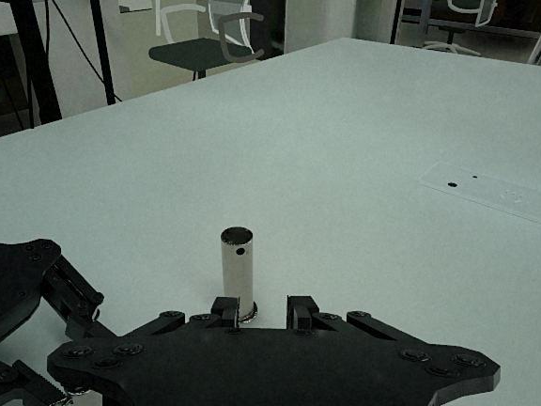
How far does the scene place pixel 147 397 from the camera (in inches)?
2.72

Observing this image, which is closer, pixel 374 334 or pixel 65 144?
pixel 374 334

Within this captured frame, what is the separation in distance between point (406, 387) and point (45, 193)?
0.428 m

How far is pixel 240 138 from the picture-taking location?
0.546m

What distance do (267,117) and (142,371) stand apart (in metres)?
0.555

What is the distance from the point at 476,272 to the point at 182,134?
373 mm

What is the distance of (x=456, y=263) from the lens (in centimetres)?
34.5

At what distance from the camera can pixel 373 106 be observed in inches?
25.75

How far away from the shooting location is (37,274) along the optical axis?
232 mm

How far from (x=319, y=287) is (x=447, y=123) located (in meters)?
0.386

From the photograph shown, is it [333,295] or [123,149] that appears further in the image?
[123,149]

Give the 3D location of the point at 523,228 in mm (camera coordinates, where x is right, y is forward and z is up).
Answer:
(220, 387, -22)

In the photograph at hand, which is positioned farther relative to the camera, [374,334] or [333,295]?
[333,295]

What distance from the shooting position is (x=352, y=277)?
327mm

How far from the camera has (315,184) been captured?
1.469 ft

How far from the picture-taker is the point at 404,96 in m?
0.697

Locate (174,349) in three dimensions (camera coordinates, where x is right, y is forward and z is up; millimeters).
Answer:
(-20, 90, -31)
